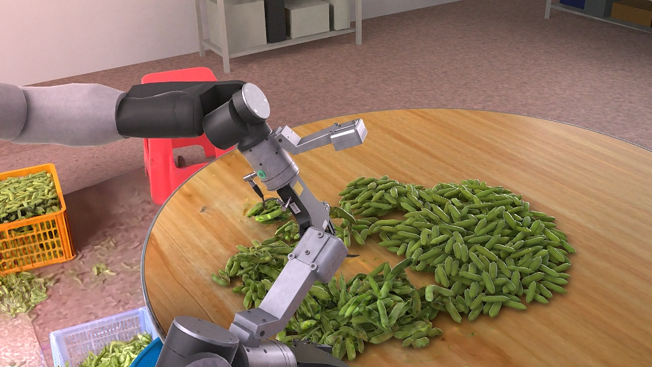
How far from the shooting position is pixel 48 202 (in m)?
2.616

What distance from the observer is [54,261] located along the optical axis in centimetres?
258.6

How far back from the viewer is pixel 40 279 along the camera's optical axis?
8.170ft

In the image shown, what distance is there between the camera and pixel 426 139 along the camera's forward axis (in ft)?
5.544

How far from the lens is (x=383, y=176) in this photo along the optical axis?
4.840 feet

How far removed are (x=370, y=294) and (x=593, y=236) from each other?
484mm

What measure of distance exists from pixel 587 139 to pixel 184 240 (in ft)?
3.211

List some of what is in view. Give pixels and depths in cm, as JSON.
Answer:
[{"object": "orange crate", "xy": [60, 222], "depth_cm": 253.6}]

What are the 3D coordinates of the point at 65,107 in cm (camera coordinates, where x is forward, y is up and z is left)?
(100.9, 10.9, 37.7)

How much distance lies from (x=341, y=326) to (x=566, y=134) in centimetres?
90.5

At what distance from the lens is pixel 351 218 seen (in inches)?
49.88

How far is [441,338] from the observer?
1.064 meters

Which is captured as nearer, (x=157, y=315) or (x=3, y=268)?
(x=157, y=315)

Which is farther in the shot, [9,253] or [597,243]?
[9,253]

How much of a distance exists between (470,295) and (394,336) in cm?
14.7

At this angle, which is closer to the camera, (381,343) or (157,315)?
(381,343)

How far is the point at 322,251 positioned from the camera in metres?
0.677

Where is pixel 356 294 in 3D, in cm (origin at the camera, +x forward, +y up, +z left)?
(113.1, -17.9, -5.0)
